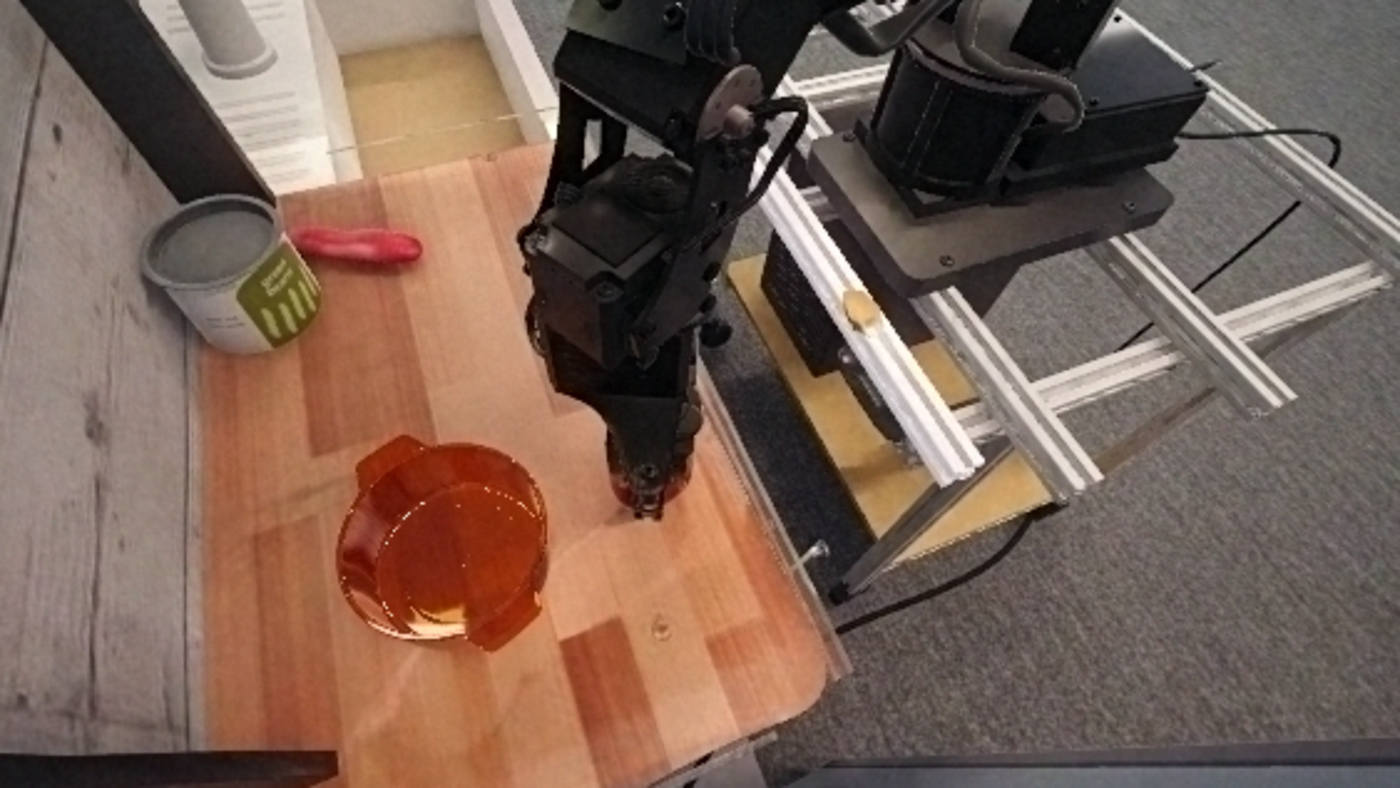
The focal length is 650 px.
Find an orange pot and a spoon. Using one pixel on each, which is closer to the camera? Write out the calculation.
Orange pot: at (448, 530), depth: about 30.4 cm
Spoon: at (401, 244), depth: about 38.2 cm
Compare the depths: 30.4 < 38.2
Closer: orange pot
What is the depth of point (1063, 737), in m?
0.748
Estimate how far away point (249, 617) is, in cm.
28.1
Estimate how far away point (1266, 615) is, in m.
0.835
